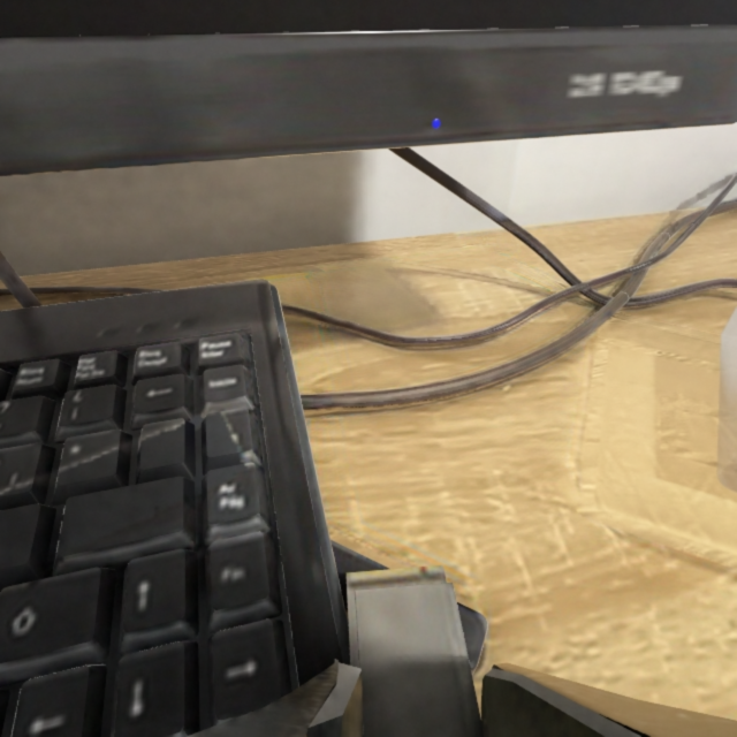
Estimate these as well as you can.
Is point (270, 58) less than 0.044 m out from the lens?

No.

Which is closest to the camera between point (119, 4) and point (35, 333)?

Point (119, 4).

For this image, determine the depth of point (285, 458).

Approx. 0.128 m.

